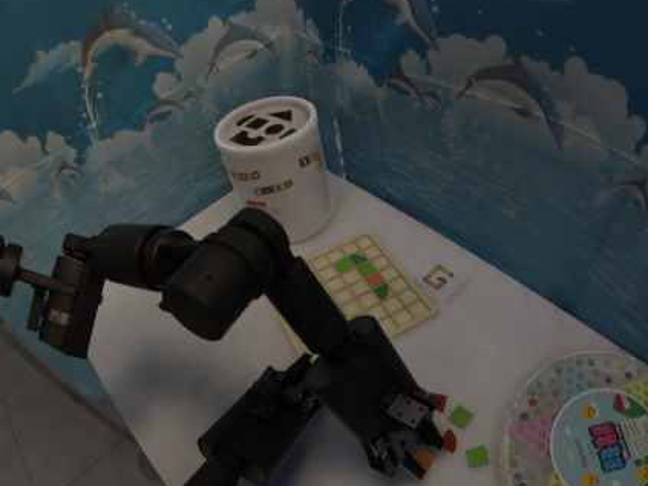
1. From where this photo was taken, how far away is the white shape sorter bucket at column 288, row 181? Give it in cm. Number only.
73.7
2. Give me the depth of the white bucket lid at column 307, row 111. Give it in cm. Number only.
76.4
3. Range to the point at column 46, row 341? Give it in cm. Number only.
45.4
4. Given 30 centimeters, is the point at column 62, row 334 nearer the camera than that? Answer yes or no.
No
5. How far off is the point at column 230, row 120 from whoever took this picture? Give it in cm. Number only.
78.3
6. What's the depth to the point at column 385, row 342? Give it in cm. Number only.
43.7
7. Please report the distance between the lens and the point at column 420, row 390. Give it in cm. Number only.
47.6
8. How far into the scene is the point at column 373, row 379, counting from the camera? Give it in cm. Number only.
42.6
